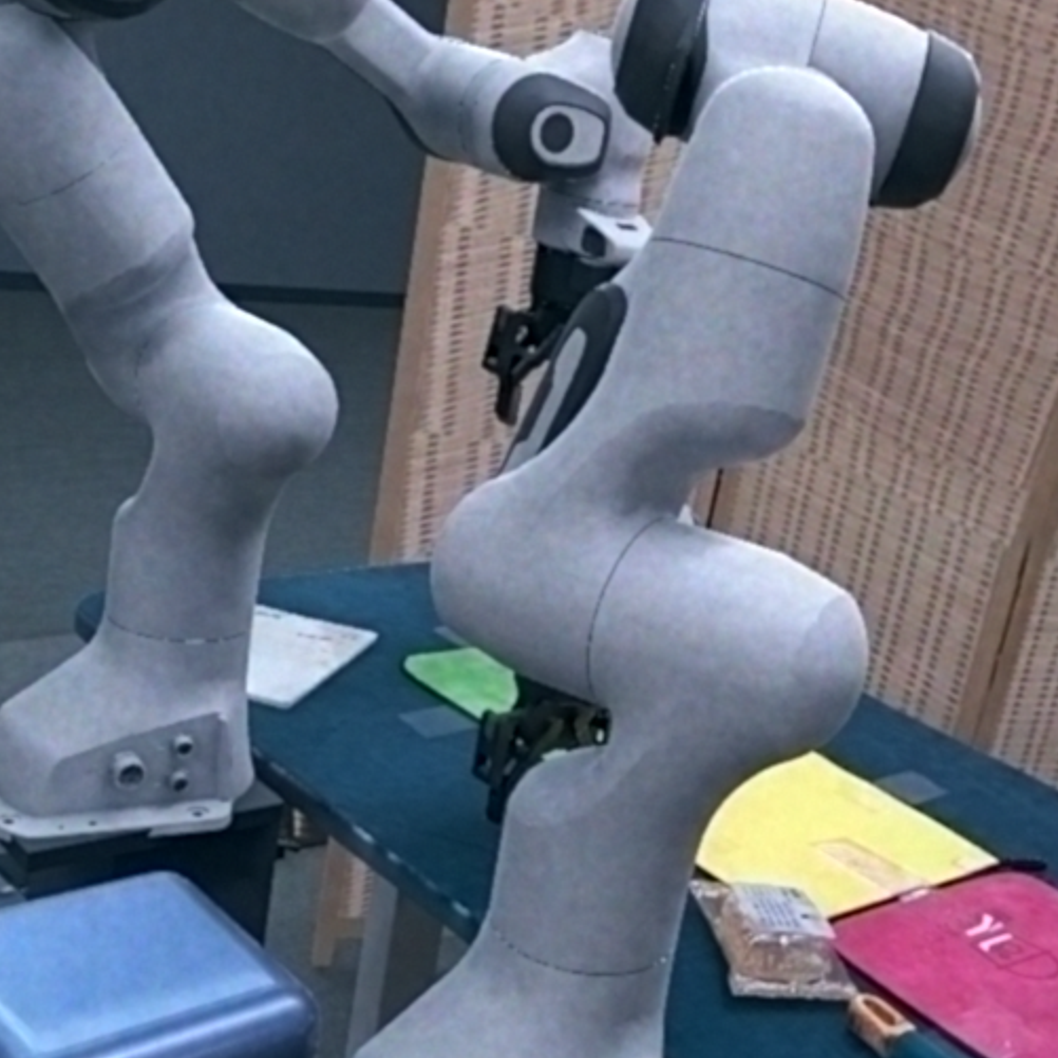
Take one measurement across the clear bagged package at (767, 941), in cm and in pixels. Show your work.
Actual size ≈ 8.4 cm
Endpoints: (727, 958), (825, 918)
Apparent size = √((825 - 727)² + (958 - 918)²) = 106 px
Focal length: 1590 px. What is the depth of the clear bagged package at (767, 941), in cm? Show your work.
Depth = focal length × actual size / apparent size = 1590 × 8.4 / 106 = 126.0 cm
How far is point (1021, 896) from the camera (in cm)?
140.2
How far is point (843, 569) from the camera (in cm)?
223.8
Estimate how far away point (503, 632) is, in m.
0.85
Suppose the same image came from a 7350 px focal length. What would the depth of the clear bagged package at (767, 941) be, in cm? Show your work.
Depth = focal length × actual size / apparent size = 7350 × 8.4 / 106 = 582.5 cm
